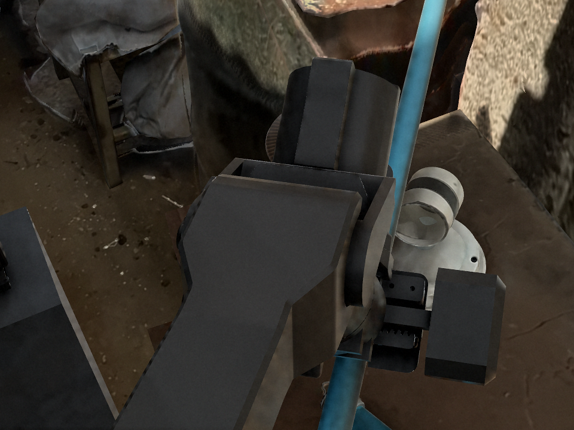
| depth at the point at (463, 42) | 124.8 cm |
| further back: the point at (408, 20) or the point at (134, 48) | the point at (134, 48) |
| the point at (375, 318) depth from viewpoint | 48.2 cm |
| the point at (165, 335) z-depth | 30.6 cm |
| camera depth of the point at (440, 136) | 94.0 cm |
